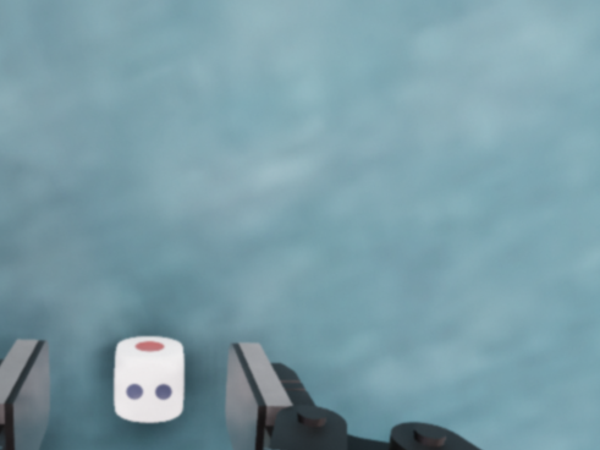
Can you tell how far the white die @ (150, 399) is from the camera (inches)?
approximately 5.8 in
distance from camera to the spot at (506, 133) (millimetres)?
approximately 176 mm
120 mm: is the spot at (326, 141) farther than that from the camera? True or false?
true
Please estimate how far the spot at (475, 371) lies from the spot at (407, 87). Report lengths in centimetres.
approximately 8.1 cm
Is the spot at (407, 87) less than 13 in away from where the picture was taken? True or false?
true
